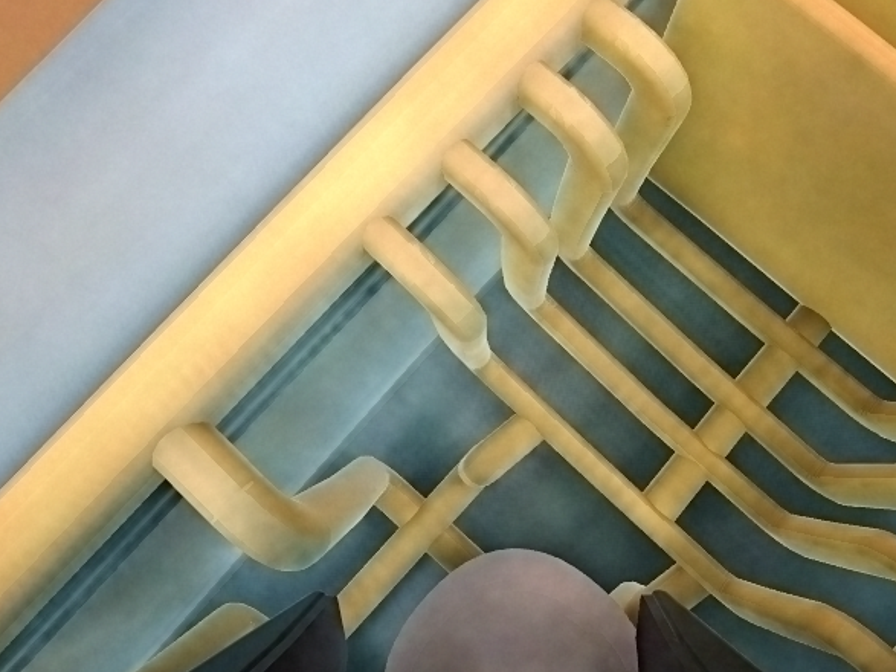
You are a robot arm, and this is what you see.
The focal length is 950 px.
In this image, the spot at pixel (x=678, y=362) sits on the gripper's right.
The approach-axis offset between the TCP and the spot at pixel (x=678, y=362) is 2cm.
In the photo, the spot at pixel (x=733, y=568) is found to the right of the gripper.
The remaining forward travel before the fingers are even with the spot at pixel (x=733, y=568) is 2cm.
